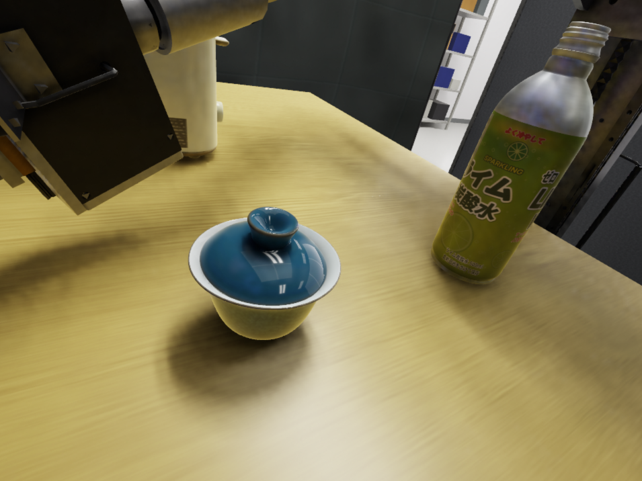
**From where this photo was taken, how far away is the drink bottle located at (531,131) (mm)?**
Roughly 214 millimetres.

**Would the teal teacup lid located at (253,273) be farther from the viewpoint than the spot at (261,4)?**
No

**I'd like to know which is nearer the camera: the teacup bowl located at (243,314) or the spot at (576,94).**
Closer: the teacup bowl located at (243,314)

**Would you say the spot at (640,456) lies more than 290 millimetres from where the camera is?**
No

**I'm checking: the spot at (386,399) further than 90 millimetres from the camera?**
Yes

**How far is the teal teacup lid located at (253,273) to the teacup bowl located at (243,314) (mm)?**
Just about 22 millimetres.

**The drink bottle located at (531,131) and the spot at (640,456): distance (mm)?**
I get 202 millimetres.

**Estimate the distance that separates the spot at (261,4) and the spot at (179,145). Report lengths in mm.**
Around 115 millimetres, point to point.

